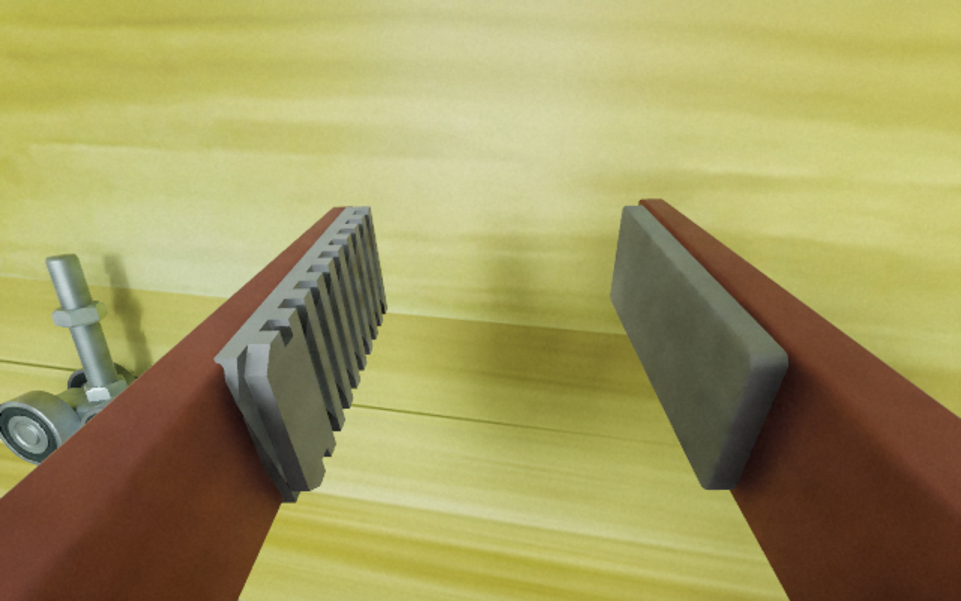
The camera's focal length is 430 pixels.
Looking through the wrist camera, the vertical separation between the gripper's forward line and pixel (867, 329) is six centimetres down.
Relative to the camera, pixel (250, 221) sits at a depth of nineteen centimetres.
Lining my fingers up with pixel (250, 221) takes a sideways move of eleven centimetres to the left.
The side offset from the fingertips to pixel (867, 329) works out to fourteen centimetres to the right.
